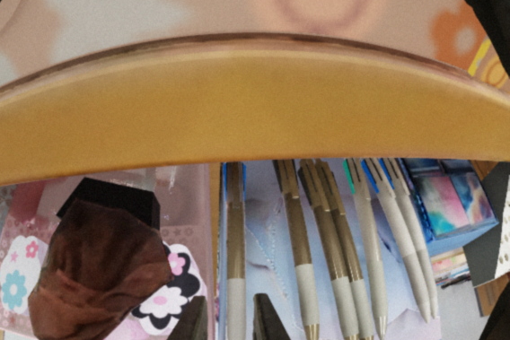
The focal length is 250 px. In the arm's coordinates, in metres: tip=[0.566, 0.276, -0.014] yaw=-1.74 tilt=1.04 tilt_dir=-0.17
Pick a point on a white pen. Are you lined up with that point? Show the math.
White pen: pixel (408, 249)
Going straight down, the gripper lands at: (230, 309)
Offset right in the picture ≈ 0.120 m
Offset up in the picture ≈ 0.028 m
Picture right, in the arm's axes = (cos(yaw), sin(yaw)) = (cos(-1.74), sin(-1.74)) = (-0.168, -0.986)
Picture up, in the arm's axes = (-sin(yaw), cos(yaw)) = (0.986, -0.168)
Move = offset right × picture right + offset up × picture up = 0.120 × (-0.168, -0.986) + 0.028 × (0.986, -0.168) = (0.007, -0.123) m
New position = tip + move = (0.566, 0.276) + (0.007, -0.123) = (0.573, 0.153) m
Distance to move = √(0.007² + (-0.123)²) = 0.123 m
Lined up (within 0.02 m)? 0.123 ≥ 0.02, so no
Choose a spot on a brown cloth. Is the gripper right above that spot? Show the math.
Brown cloth: pixel (103, 288)
Going straight down, the gripper lands at: (230, 309)
Offset right in the picture ≈ -0.088 m
Offset up in the picture ≈ 0.010 m
Picture right, in the arm's axes = (cos(yaw), sin(yaw)) = (cos(-1.74), sin(-1.74)) = (-0.168, -0.986)
Picture up, in the arm's axes = (-sin(yaw), cos(yaw)) = (0.986, -0.168)
Move = offset right × picture right + offset up × picture up = -0.088 × (-0.168, -0.986) + 0.010 × (0.986, -0.168) = (0.025, 0.085) m
New position = tip + move = (0.566, 0.276) + (0.025, 0.085) = (0.591, 0.361) m
Distance to move = √(0.025² + 0.085²) = 0.089 m
Lined up (within 0.02 m)? 0.089 ≥ 0.02, so no
